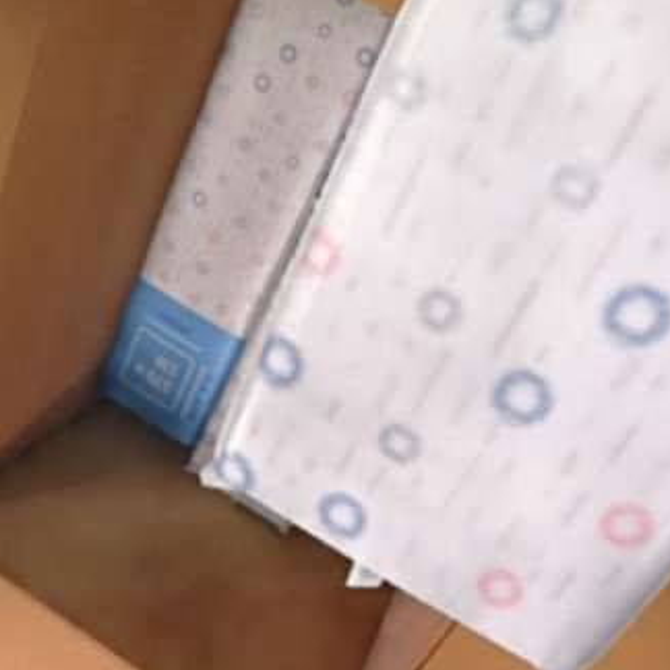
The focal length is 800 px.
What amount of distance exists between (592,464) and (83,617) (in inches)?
13.93

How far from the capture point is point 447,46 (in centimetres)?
11.9

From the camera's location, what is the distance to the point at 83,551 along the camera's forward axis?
44.7cm

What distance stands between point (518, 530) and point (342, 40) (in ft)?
1.147

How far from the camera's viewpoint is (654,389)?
124 mm

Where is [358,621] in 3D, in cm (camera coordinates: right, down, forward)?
(1.5, 18.5, 50.2)

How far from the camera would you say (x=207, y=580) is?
472mm

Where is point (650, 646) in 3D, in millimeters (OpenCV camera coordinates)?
(120, 119, 302)

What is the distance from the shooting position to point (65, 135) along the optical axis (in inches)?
14.01

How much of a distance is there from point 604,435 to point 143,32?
31.7 centimetres

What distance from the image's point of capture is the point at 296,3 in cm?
43.3

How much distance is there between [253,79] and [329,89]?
4.5cm

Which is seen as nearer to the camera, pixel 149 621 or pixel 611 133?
pixel 611 133

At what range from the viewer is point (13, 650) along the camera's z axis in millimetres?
430

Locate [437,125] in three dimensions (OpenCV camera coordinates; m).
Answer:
(0.015, -0.031, 0.123)

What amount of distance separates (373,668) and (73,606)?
16.8cm

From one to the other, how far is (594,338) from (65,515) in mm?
409

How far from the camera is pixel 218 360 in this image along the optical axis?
0.512m

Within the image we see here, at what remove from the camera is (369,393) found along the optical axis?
139 millimetres
